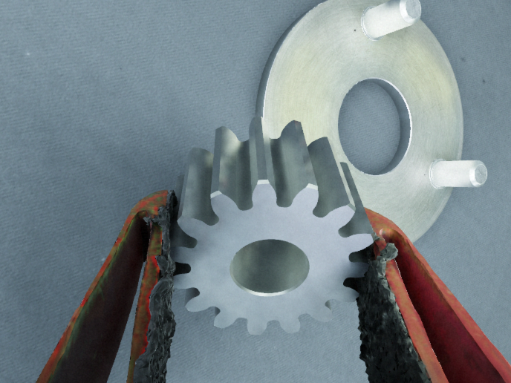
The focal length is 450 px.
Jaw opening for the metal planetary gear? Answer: It measures about 38 mm.
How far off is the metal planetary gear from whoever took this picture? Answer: The metal planetary gear sits about 82 mm away.
